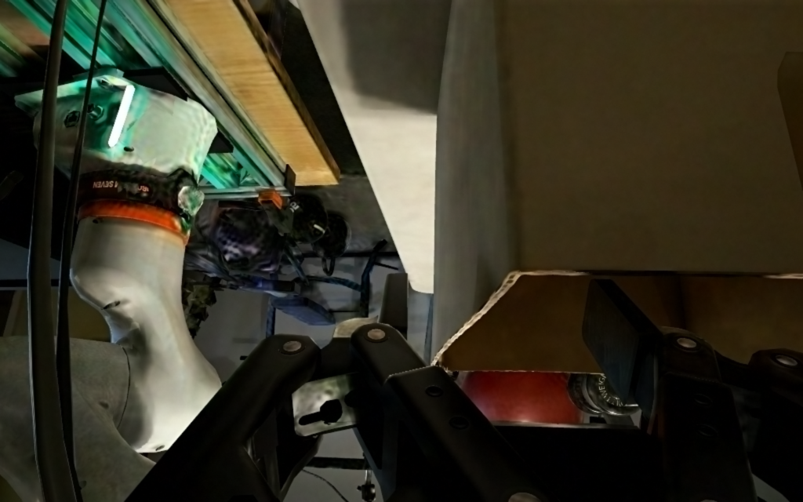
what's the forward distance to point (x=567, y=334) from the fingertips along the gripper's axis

0.186 m

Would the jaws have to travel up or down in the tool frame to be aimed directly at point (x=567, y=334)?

down

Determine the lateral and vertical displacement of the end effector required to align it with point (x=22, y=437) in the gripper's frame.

left by 0.347 m, then down by 0.219 m

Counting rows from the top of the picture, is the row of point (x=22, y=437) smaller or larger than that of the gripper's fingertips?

larger

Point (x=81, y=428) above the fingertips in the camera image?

no

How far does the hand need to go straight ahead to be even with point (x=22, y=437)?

0.184 m

